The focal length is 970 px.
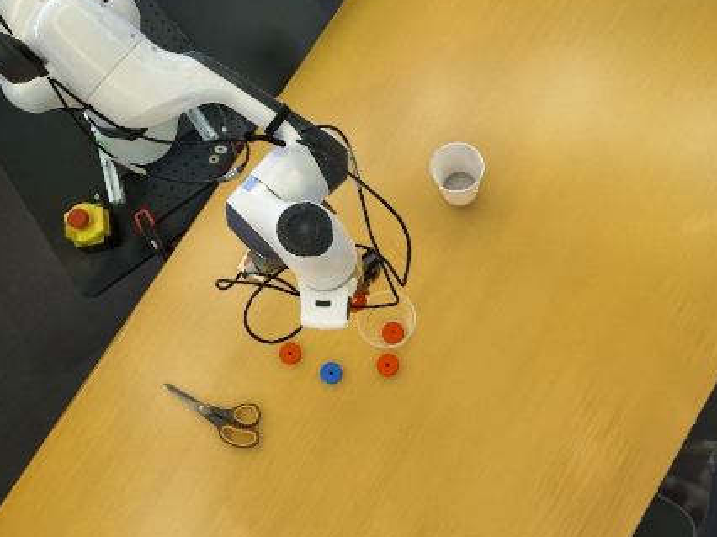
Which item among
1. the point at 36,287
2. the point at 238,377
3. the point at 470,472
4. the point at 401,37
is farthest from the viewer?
the point at 36,287

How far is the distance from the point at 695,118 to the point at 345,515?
90.6 cm

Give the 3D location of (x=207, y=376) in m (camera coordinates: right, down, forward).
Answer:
(-0.263, 0.188, 1.689)

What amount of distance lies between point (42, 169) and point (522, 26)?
39.07 inches

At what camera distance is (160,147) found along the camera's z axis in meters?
1.863

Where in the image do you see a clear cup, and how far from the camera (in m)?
(372,324), 1.631 m

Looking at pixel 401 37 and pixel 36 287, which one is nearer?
pixel 401 37

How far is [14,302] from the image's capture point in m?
2.886

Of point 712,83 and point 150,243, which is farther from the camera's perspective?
point 150,243

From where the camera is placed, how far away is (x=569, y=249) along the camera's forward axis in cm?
165.8

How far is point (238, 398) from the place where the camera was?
1.670 metres

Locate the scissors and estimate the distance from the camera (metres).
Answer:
(204, 413), 1.664 metres

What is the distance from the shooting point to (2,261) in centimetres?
292.9

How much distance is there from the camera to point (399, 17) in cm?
183.2

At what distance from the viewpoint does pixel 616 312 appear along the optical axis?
63.66 inches

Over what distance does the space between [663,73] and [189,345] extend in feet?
3.185

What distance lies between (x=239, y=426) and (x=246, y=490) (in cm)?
10.7

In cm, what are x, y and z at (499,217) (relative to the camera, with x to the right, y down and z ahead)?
(24.5, -8.8, 169.2)

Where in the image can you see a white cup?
(463,164)

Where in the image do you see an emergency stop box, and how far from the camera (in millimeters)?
[95,236], 1824 millimeters

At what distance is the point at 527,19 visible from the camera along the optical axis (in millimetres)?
1791
